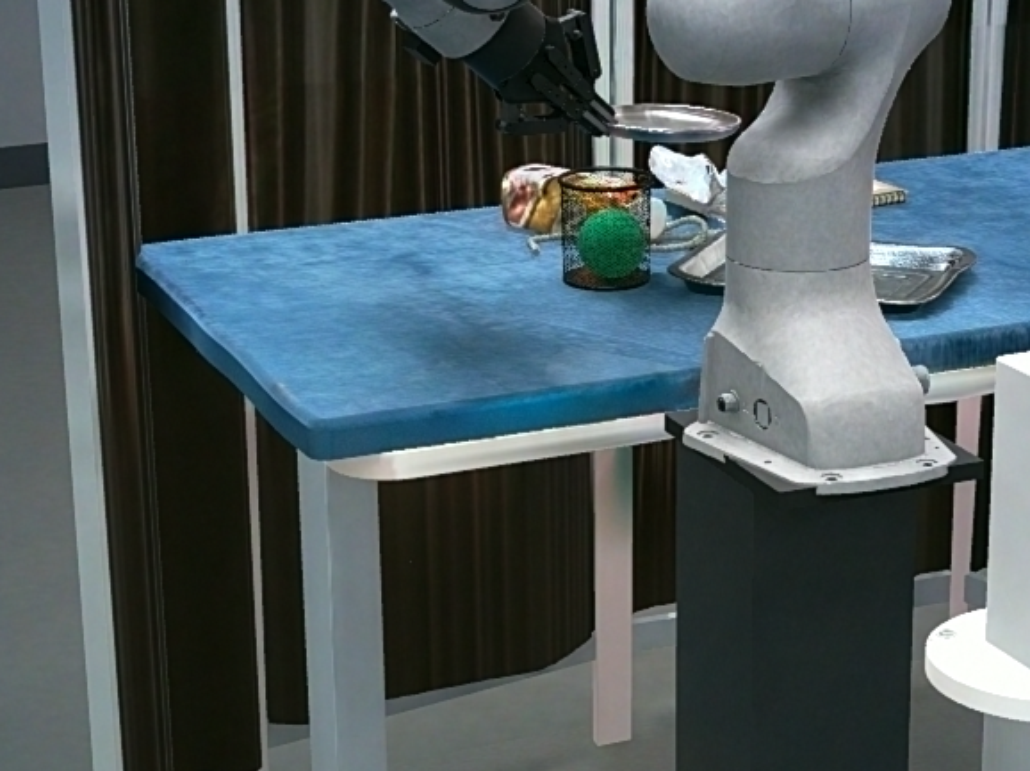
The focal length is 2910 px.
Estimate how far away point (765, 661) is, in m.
2.233
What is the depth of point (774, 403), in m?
2.158
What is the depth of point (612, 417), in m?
2.407
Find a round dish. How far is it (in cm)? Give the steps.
Location: (635, 120)
Edge pixels: (605, 123), (739, 123)
Span in pixels = 739 - 605 = 134 px
Physical span ≈ 12.0 cm
Depth = focal length · physical span / span in pixels = 2910 · 12.0 / 134 = 260.6 cm
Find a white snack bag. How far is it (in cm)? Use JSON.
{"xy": [703, 180], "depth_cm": 288.1}
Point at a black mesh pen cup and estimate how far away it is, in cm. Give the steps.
Location: (580, 282)
Edge pixels: (561, 228), (650, 228)
Span in pixels = 650 - 561 = 89 px
Physical span ≈ 8.1 cm
Depth = focal length · physical span / span in pixels = 2910 · 8.1 / 89 = 264.8 cm
